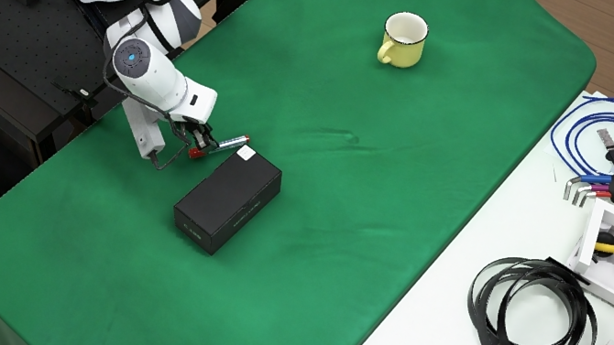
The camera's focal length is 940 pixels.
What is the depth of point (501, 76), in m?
2.061
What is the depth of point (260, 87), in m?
2.026
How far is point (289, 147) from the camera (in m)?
1.941
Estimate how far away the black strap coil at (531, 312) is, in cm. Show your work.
Physical size ≈ 22.7 cm
Edges: (468, 312), (594, 312)
Size in the image = 594 - 468 = 126 px
Depth = focal length · physical size / size in the image = 940 · 22.7 / 126 = 169.3 cm
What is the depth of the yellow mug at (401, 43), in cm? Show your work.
Physical size ≈ 12.1 cm
Edges: (396, 66), (410, 12)
Size in the image = √((410 - 396)² + (66 - 12)²) = 56 px
Depth = focal length · physical size / size in the image = 940 · 12.1 / 56 = 203.1 cm
